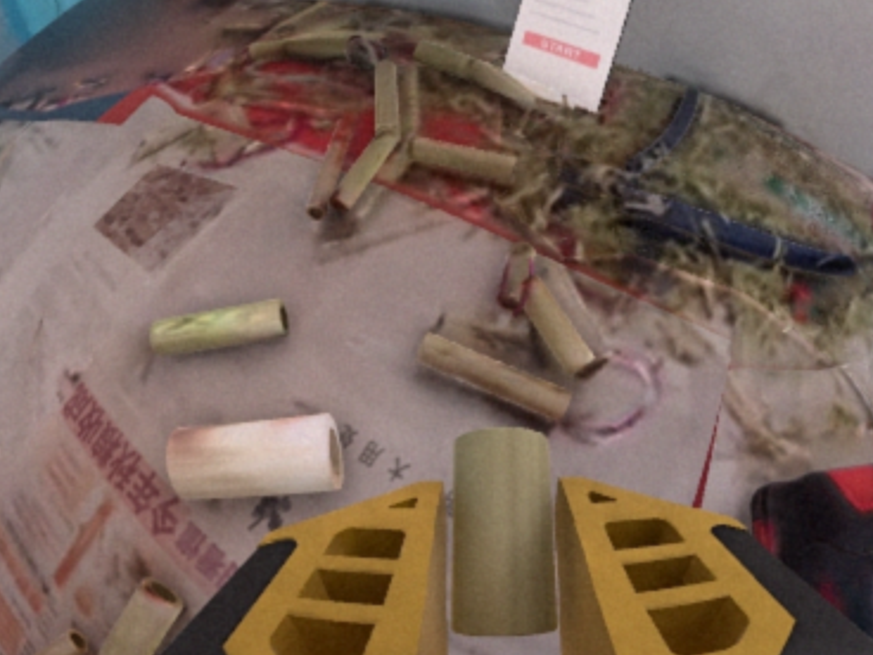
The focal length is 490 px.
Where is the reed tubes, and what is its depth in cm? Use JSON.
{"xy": [492, 373], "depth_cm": 19.9}
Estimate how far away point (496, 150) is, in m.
0.290
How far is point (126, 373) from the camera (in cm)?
19.7
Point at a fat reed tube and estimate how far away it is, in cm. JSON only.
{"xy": [245, 452], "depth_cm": 15.8}
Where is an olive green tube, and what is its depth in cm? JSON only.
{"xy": [523, 592], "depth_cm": 7.1}
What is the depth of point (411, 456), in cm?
19.2
